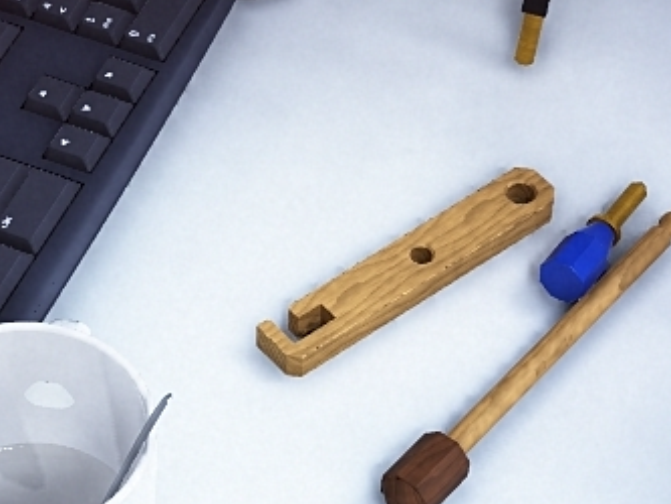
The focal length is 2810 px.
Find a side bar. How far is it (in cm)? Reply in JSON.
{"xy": [355, 317], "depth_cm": 103.0}
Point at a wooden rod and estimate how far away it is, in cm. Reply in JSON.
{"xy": [434, 476], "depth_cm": 98.0}
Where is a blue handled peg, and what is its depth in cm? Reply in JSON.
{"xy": [579, 248], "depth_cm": 104.3}
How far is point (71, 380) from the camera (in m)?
0.90
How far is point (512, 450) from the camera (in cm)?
101.2
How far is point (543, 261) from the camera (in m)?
1.06
